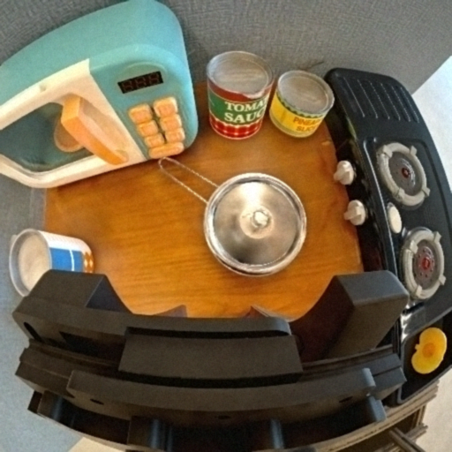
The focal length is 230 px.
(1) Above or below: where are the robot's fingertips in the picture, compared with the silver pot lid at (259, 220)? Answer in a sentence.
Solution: In the picture, the robot's fingertips are below the silver pot lid at (259, 220).
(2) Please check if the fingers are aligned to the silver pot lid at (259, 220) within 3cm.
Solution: No.
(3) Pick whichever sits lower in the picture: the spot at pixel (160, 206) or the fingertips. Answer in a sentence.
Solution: In the picture, the fingertips appear lower than the spot at pixel (160, 206).
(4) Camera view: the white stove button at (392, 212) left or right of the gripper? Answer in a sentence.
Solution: In the photo, the white stove button at (392, 212) is found to the right of the gripper.
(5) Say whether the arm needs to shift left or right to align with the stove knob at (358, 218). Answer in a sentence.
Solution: In the photo, the stove knob at (358, 218) is found to the right of the gripper.
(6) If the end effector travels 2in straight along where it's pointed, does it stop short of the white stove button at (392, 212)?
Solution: Yes.
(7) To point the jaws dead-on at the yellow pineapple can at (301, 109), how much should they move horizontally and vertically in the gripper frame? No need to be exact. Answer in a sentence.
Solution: The sideways and vertical offset from the gripper's axis to the yellow pineapple can at (301, 109) is 9cm right and 13cm up.
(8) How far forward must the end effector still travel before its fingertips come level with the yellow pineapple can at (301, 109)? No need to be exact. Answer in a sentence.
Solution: Depth-wise, along the approach, the yellow pineapple can at (301, 109) lies in front of the fingers by 14cm.
